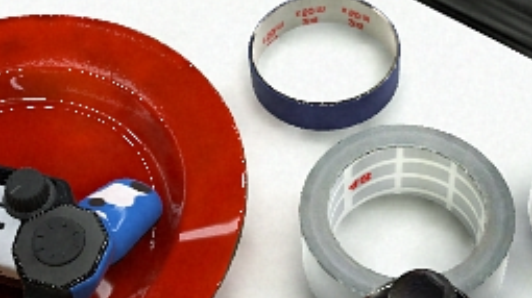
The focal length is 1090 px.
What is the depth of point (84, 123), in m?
0.631
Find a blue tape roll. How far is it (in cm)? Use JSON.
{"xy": [326, 5], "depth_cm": 65.3}
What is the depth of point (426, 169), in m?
0.562
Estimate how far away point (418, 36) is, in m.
0.653
